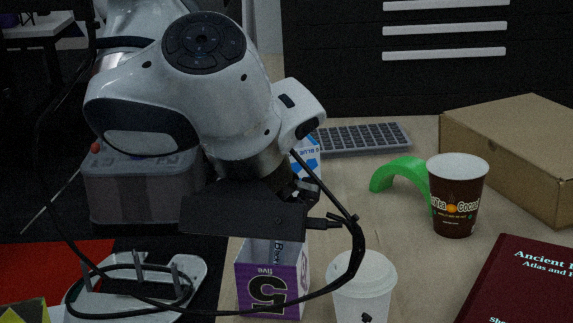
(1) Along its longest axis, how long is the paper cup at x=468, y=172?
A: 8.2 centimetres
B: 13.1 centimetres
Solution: B
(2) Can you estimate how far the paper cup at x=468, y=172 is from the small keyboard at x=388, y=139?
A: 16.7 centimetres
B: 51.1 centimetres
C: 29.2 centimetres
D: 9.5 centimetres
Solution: C
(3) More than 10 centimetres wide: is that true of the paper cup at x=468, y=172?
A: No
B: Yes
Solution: A
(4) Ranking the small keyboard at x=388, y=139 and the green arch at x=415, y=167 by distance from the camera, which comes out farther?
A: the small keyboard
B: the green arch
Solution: A
